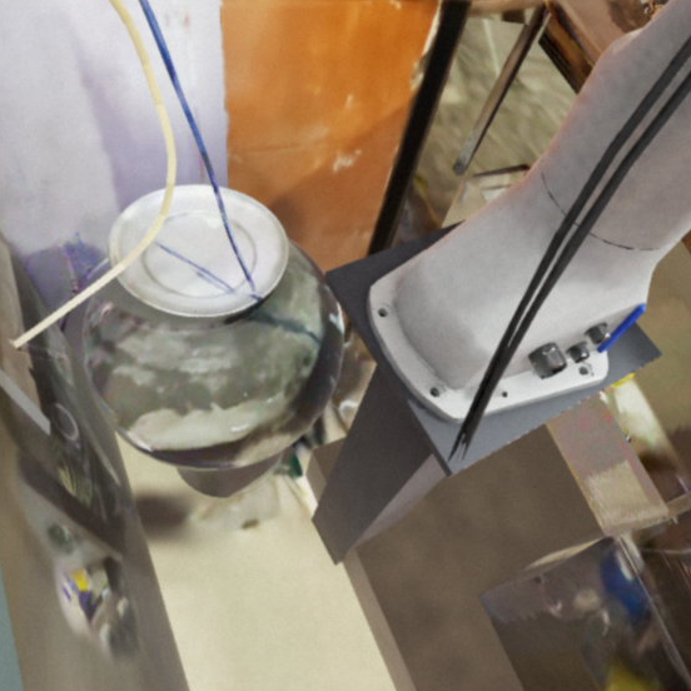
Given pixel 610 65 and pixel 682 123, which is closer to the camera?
pixel 682 123

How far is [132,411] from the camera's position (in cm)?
79.5

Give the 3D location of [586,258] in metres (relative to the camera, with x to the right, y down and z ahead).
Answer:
(0.161, -0.058, 0.384)

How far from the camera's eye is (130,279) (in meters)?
0.723

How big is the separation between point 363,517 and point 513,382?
53.3 cm

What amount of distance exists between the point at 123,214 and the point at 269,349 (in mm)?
260

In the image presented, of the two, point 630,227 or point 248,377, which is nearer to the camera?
point 630,227

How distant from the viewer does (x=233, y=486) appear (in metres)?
1.245

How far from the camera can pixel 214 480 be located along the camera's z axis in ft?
3.918

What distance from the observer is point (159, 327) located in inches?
30.15

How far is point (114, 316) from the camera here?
2.604ft

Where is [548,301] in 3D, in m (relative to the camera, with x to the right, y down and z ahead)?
(0.141, -0.031, 0.400)

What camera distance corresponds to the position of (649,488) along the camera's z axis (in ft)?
2.646

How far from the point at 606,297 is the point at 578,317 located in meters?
0.023

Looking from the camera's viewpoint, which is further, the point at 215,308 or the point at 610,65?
the point at 215,308

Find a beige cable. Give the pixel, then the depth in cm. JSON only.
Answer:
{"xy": [155, 94], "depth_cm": 50.7}

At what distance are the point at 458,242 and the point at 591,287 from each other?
0.099 meters

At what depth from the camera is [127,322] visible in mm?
782
